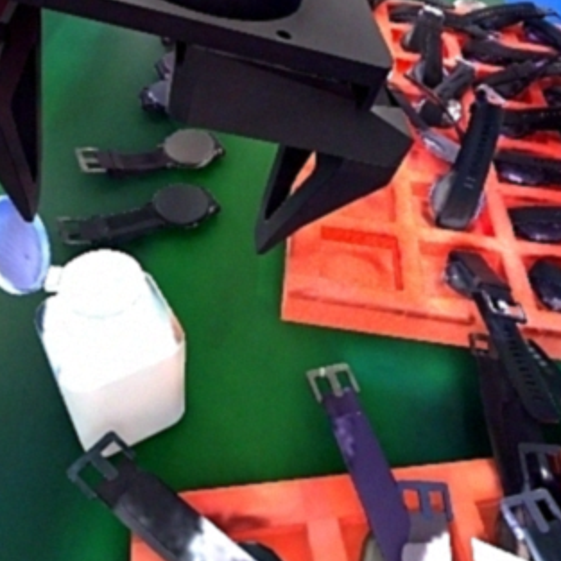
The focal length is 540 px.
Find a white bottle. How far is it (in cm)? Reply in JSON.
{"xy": [133, 393], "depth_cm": 26.4}
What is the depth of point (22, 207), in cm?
18.8
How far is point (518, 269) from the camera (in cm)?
39.4
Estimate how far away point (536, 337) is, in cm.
36.4
